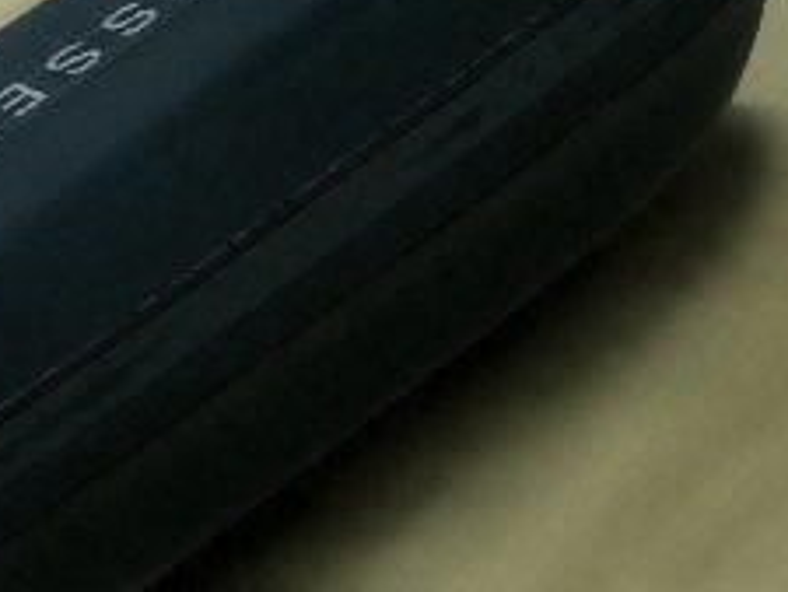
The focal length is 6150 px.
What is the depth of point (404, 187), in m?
0.723
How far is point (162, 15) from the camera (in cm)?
74.1
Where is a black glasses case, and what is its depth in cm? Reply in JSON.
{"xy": [117, 215], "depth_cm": 71.4}
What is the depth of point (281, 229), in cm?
71.8
